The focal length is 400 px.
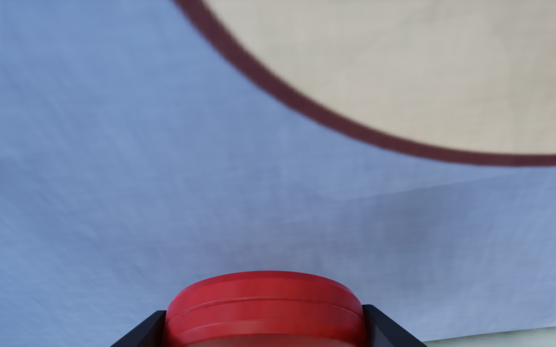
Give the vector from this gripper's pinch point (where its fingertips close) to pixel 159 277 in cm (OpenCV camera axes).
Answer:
(-3.3, -0.9, 1.4)

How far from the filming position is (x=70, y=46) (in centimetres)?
6.7

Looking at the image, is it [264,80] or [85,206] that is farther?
[85,206]

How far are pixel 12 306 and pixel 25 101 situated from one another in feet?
0.302

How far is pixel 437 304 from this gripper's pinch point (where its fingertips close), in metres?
0.062

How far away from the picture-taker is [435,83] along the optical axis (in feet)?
0.247

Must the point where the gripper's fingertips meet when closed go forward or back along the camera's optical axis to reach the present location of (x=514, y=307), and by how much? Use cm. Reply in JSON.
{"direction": "forward", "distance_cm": 2.6}

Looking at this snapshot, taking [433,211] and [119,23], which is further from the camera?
[433,211]

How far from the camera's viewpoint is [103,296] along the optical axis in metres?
0.131

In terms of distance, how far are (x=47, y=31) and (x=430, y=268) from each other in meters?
0.114

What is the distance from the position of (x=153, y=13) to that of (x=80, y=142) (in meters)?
0.035

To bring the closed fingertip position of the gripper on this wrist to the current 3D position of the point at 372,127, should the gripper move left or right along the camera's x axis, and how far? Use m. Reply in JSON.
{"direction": "right", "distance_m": 0.023}

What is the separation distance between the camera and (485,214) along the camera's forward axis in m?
0.106

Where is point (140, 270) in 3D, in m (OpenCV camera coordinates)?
(-0.041, 0.029, 0.120)

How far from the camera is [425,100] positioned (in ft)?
0.256

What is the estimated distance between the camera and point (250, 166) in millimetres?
90

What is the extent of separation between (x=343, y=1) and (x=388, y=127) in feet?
0.096

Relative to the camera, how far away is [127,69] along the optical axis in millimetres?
71

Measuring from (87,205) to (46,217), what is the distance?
1.2 centimetres

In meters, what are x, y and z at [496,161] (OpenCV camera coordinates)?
(0.050, -0.003, 0.091)

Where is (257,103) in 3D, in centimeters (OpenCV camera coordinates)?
(-0.4, -1.3, 7.7)

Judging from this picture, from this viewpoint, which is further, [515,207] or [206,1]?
[515,207]

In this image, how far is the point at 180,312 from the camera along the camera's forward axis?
0.092 m

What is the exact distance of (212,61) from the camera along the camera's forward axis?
70 mm
